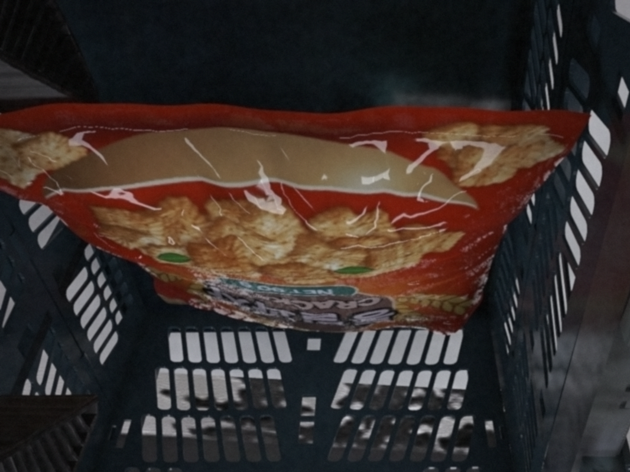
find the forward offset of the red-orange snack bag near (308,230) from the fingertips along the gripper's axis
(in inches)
0.4 in

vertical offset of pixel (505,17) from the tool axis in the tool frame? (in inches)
Up: 3.4 in

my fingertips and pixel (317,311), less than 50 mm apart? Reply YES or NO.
NO

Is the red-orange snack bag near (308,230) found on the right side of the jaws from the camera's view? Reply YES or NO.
YES

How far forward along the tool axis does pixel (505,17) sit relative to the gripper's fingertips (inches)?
2.8 in

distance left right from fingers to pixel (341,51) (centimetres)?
Right: 6.7 cm

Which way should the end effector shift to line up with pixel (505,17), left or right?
Right

